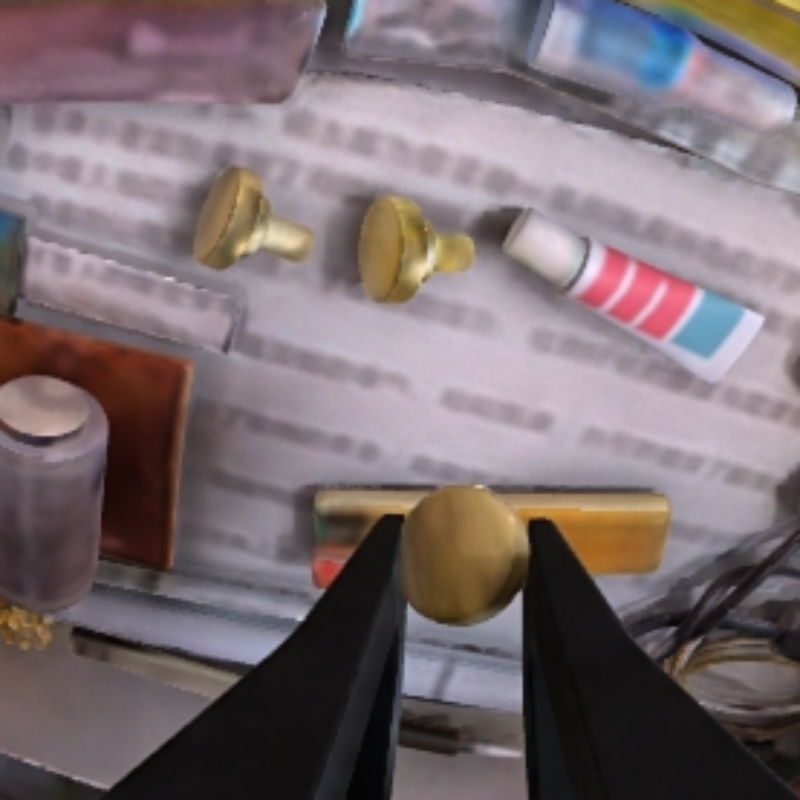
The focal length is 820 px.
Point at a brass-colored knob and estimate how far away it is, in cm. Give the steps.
Position in the image: (451, 529)
Edge pixels: (461, 626), (467, 484)
Apparent size = sqrt((467 - 461)^2 + (626 - 484)^2) = 142 px
Physical size: about 1.7 cm
Distance from the camera = focal length * physical size / apparent size = 820 * 1.7 / 142 = 9.8 cm
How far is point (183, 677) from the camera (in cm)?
20.8
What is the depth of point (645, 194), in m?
0.137
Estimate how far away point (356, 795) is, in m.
0.090
